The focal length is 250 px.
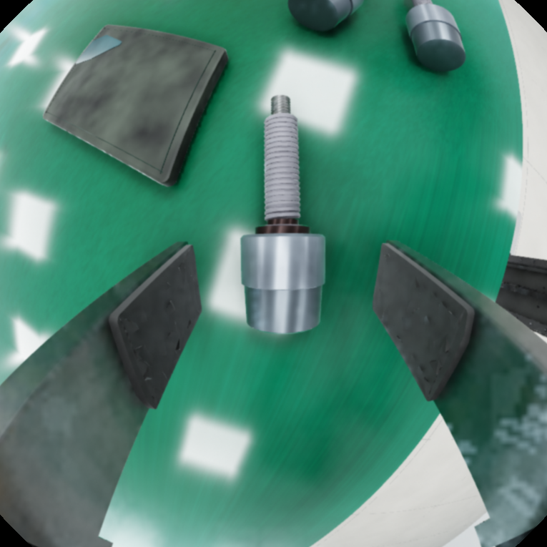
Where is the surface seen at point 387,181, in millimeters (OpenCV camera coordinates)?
(54, -44, 106)

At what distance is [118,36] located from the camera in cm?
8.4

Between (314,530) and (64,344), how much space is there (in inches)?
10.75

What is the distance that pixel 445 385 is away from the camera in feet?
0.132

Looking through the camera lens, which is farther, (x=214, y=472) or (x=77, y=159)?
(x=214, y=472)

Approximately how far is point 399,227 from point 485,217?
6.3 centimetres

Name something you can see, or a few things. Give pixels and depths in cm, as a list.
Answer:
- grey coil spring [284, 149]: 8.5 cm
- grey metal cylinder [269, 258]: 8.0 cm
- dark grey rectangular slab [139, 79]: 9.0 cm

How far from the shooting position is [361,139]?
10.3 centimetres

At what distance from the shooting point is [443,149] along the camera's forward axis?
10.2cm

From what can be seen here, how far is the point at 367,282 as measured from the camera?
4.44 inches

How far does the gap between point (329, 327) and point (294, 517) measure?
18.5cm

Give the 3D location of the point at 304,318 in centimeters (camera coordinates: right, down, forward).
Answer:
(1.1, 1.5, 8.5)

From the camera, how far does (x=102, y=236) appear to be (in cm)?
11.2

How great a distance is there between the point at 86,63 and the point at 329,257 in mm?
192

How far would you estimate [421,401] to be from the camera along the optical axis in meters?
0.122

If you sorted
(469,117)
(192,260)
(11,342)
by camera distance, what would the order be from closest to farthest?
(192,260) → (469,117) → (11,342)

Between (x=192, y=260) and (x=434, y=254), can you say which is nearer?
(x=192, y=260)

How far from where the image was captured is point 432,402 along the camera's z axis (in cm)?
12.3
